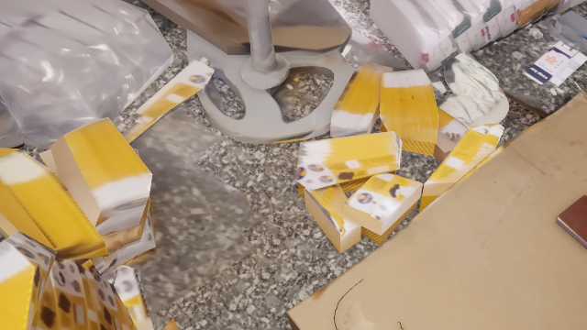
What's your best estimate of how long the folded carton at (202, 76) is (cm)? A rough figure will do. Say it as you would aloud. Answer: twenty-two centimetres
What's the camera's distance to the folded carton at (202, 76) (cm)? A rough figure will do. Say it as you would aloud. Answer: one hundred seventy-eight centimetres
